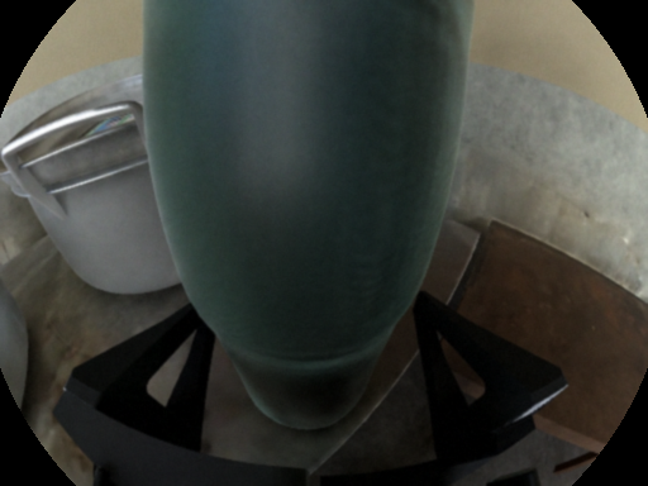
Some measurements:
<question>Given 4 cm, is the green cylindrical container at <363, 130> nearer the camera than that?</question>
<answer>yes</answer>
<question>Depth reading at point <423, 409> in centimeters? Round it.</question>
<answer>82</answer>
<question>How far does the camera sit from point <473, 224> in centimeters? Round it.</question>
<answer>72</answer>
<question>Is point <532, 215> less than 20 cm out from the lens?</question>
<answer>no</answer>
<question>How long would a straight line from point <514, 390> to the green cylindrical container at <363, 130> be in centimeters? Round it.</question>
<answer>7</answer>
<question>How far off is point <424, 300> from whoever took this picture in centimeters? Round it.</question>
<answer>10</answer>
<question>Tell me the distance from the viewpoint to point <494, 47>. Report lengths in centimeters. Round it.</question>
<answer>40</answer>
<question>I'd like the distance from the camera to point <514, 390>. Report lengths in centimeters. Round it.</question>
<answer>4</answer>
